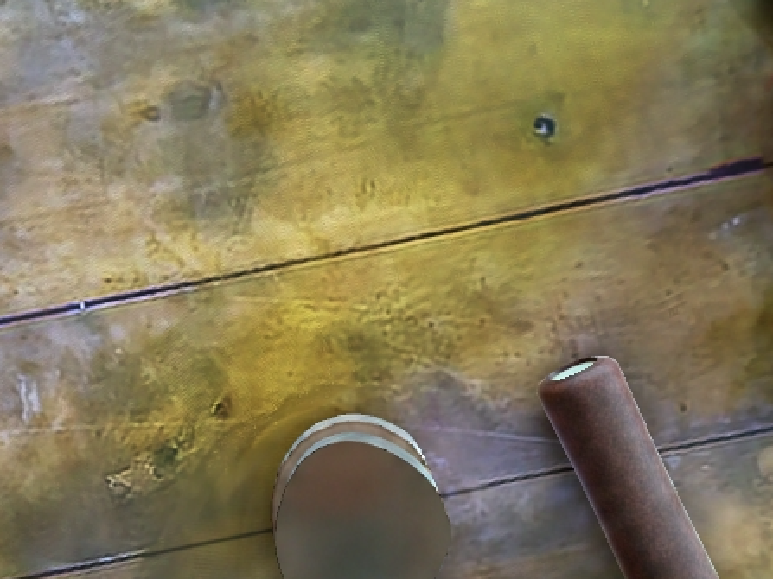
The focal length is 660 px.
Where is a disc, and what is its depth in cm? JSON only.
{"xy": [362, 498], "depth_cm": 23.9}
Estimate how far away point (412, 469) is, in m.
0.24
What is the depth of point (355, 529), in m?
0.24
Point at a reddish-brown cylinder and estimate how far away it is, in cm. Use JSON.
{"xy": [597, 413], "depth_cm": 24.7}
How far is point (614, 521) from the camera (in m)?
0.25
